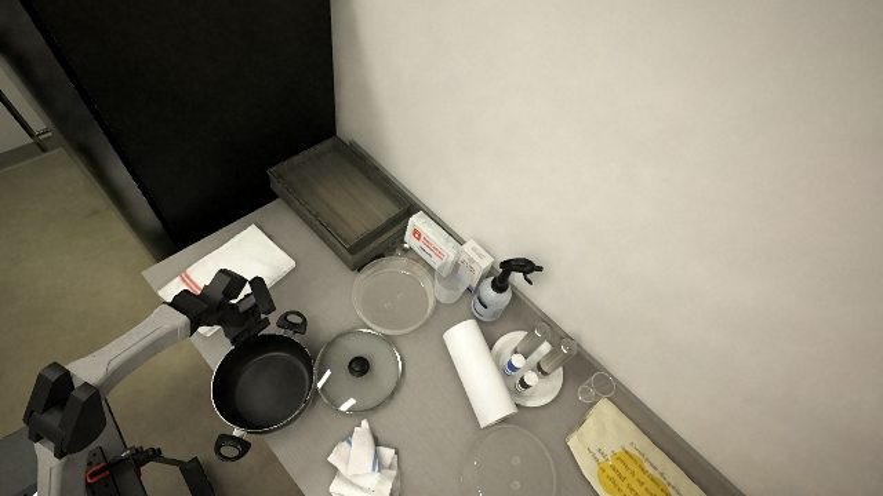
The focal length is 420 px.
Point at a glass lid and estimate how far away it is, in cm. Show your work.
Location: (344, 363)
Endpoints: (358, 327), (358, 414)
Size in the image = 414 − 327 = 87 px
True size ≈ 24.5 cm
Distance from the camera = focal length × true size / size in the image = 420 × 24.5 / 87 = 118.3 cm
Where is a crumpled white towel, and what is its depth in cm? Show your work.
Location: (348, 459)
Endpoints: (328, 457), (397, 457)
Size in the image = 397 − 328 = 69 px
True size ≈ 17.5 cm
Distance from the camera = focal length × true size / size in the image = 420 × 17.5 / 69 = 106.5 cm
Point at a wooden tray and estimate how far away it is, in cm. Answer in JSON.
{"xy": [329, 194], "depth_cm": 147.2}
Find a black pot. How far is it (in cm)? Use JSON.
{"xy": [250, 383], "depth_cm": 115.0}
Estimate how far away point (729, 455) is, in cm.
107.1
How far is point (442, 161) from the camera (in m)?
1.257
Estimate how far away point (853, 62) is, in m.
0.534
